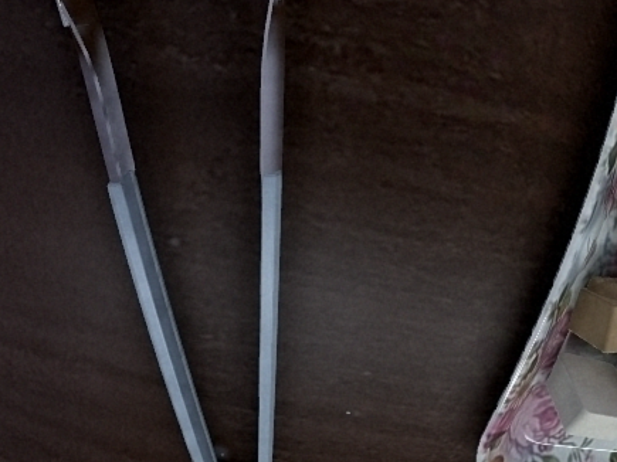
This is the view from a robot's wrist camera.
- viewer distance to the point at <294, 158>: 15.2 cm
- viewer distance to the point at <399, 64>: 14.4 cm
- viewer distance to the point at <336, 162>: 15.3 cm
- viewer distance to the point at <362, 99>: 14.7 cm
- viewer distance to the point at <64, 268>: 16.3 cm
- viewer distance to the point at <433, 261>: 16.3 cm
